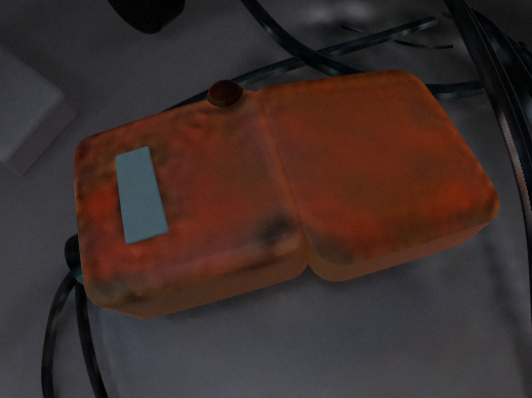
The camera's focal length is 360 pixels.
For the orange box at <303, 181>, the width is 7.8 centimeters.
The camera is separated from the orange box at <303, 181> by 13.0 centimeters.
